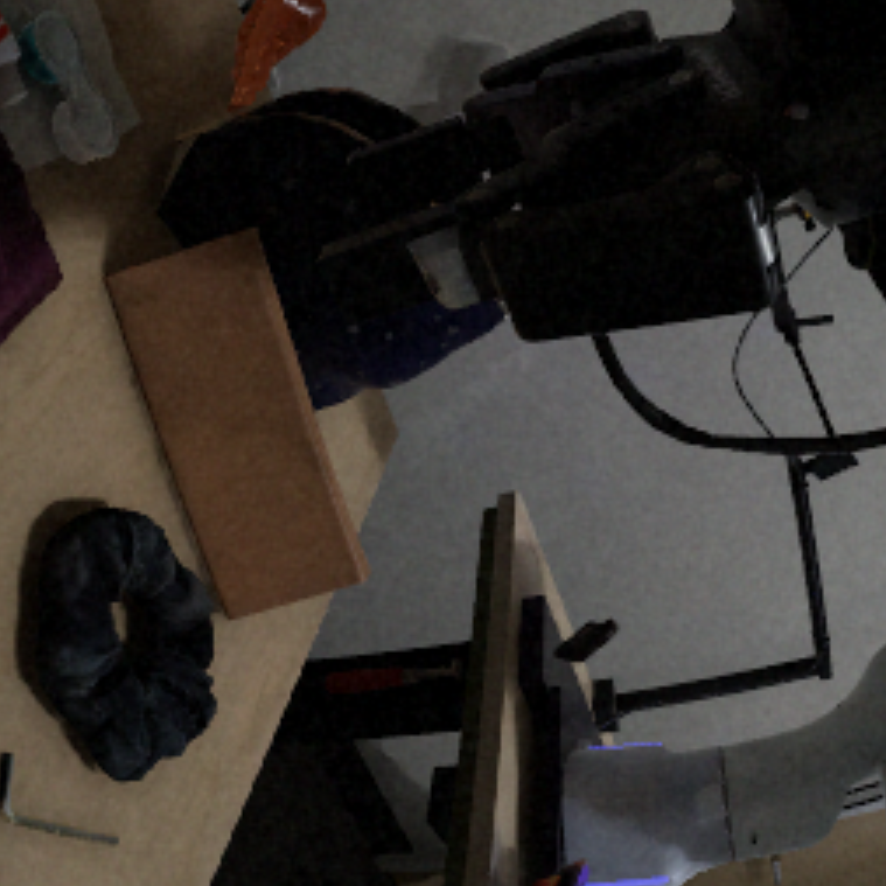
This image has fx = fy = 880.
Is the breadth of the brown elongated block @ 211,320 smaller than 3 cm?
no

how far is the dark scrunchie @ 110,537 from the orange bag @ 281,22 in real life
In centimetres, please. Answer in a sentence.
The orange bag @ 281,22 and the dark scrunchie @ 110,537 are 32.3 cm apart.

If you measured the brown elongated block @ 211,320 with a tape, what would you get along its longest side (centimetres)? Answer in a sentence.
Physically, the brown elongated block @ 211,320 is about 15.9 cm in length.

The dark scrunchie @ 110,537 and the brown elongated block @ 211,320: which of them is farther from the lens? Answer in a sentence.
When the dark scrunchie @ 110,537 and the brown elongated block @ 211,320 are compared by camera distance, the farther is the brown elongated block.

